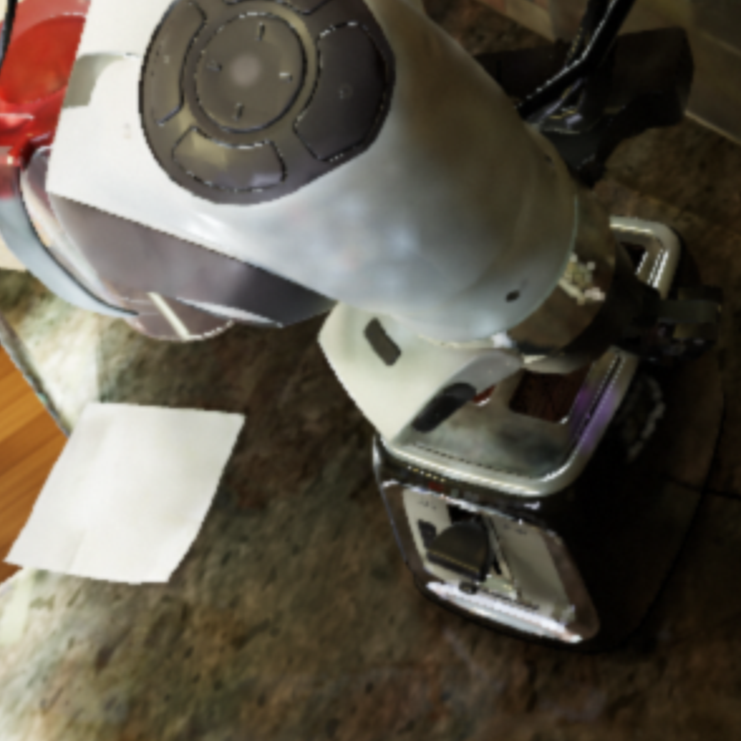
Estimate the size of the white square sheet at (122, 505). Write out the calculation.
Actual size ≈ 15.9 cm
Edges: (85, 576), (173, 408)
Size in the image = √((173 - 85)² + (576 - 408)²) = 190 px
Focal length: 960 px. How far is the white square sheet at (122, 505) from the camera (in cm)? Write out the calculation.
Depth = focal length · actual size / size in the image = 960 · 15.9 / 190 = 80.3 cm
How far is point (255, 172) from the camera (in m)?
0.245
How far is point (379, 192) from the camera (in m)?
0.253
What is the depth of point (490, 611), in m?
0.635
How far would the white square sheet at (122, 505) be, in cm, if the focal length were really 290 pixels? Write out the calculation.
Depth = focal length · actual size / size in the image = 290 · 15.9 / 190 = 24.3 cm
